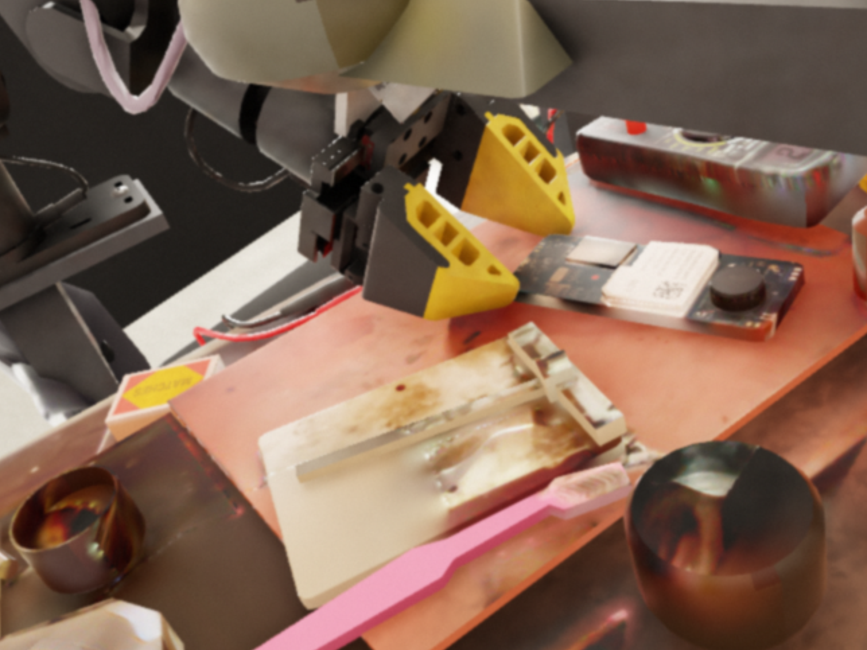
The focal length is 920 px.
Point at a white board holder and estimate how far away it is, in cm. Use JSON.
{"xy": [505, 390], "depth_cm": 34.4}
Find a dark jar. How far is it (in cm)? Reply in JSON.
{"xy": [715, 548], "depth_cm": 26.0}
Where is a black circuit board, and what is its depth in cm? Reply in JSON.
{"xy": [699, 291], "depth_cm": 36.8}
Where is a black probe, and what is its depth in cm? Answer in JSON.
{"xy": [299, 304], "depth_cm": 48.4}
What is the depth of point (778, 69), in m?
0.19
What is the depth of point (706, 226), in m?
0.41
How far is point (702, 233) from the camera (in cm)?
41.1
